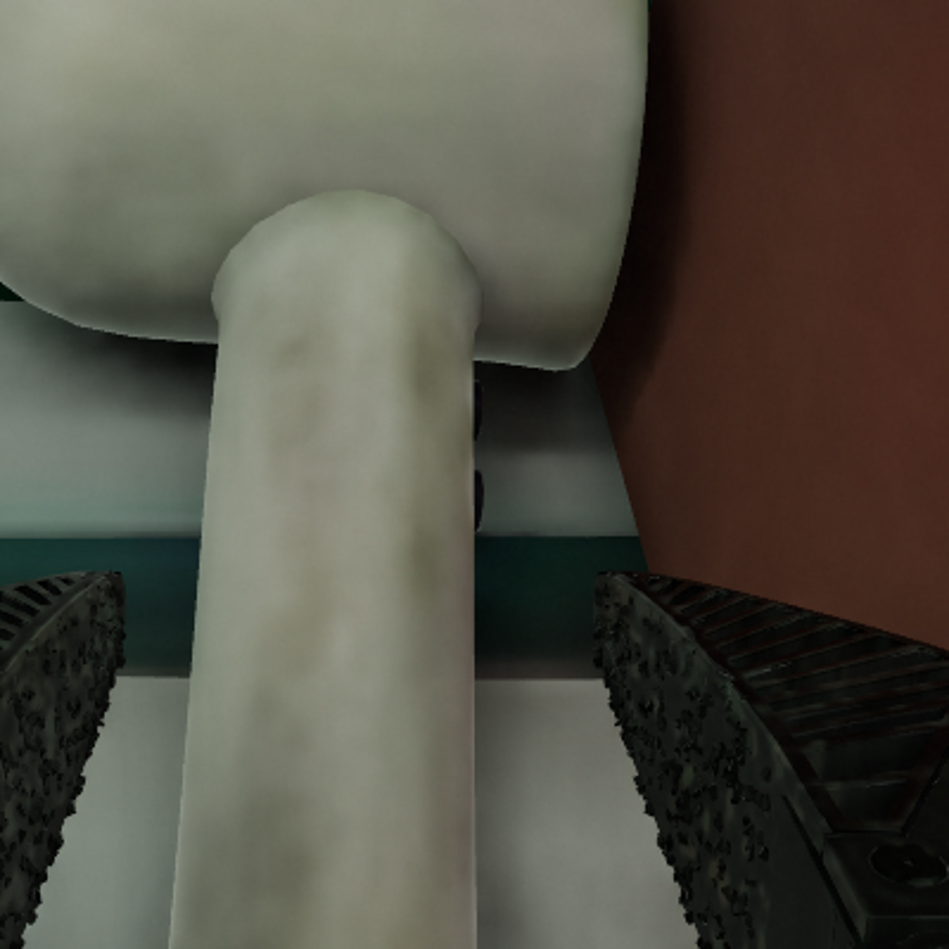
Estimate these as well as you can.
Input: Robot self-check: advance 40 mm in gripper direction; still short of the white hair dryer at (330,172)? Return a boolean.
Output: True
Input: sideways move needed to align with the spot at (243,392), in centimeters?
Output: 1.6 cm left
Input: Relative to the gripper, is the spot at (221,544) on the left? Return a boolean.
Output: True
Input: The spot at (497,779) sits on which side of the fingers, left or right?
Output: Right
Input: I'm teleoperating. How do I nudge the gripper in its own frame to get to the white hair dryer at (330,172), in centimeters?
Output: 0.4 cm left; 4.1 cm up; 6.5 cm forward
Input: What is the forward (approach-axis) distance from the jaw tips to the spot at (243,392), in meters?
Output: Approximately 0.046 m
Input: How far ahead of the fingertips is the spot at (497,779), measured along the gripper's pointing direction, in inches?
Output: Approximately 1.8 in
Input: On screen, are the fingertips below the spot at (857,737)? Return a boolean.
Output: False
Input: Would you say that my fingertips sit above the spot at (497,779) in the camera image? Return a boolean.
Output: True
